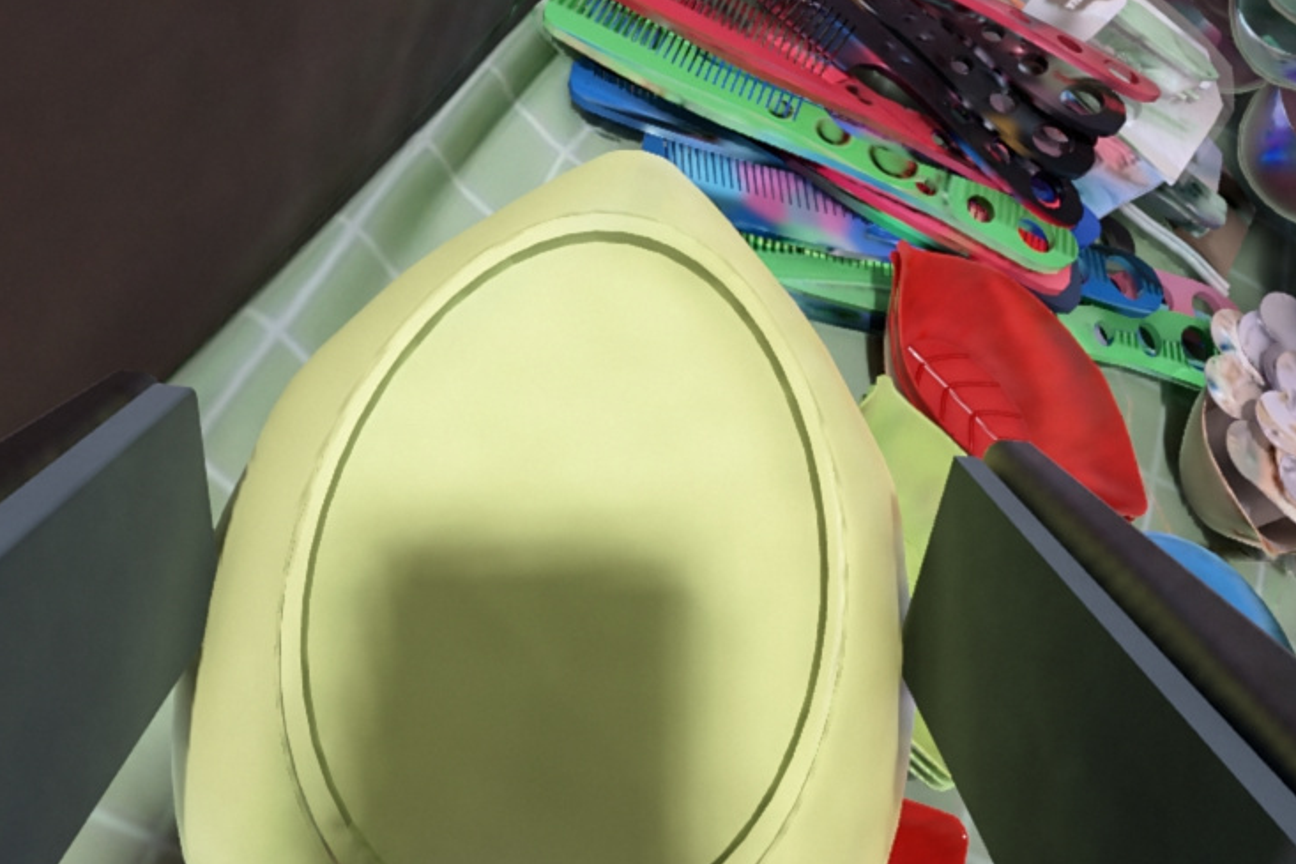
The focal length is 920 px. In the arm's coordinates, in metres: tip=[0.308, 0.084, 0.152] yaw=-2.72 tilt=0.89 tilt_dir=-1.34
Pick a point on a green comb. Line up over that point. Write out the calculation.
Green comb: pixel (736, 113)
Going straight down, the gripper lands at: (390, 756)
Gap right in the image: about 0.086 m
Gap up in the image: about 0.226 m
Image right, in the arm's axes = (cos(yaw), sin(yaw)) = (cos(-2.72), sin(-2.72)) = (-0.912, -0.409)
Image up, in the arm's axes = (-sin(yaw), cos(yaw)) = (0.409, -0.912)
Move = gap right * image right + gap up * image up = 0.086 * (-0.912, -0.409) + 0.226 * (0.409, -0.912) = (0.014, -0.241) m
Goal = tip + move = (0.308, 0.084) + (0.014, -0.241) = (0.322, -0.157) m
Length of the move = sqrt(0.014^2 + (-0.241)^2) = 0.241 m
Lined up before the move (within 0.02 m)? 0.241 >= 0.02, so no
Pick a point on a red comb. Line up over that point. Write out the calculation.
Red comb: pixel (891, 209)
Going straight down, the gripper lands at: (390, 756)
Gap right in the image: about 0.147 m
Gap up in the image: about 0.206 m
Image right, in the arm's axes = (cos(yaw), sin(yaw)) = (cos(-2.72), sin(-2.72)) = (-0.912, -0.409)
Image up, in the arm's axes = (-sin(yaw), cos(yaw)) = (0.409, -0.912)
Move = gap right * image right + gap up * image up = 0.147 * (-0.912, -0.409) + 0.206 * (0.409, -0.912) = (-0.050, -0.248) m
Goal = tip + move = (0.308, 0.084) + (-0.050, -0.248) = (0.258, -0.164) m
Length of the move = sqrt((-0.050)^2 + (-0.248)^2) = 0.253 m
Lined up before the move (within 0.02 m)? 0.253 >= 0.02, so no
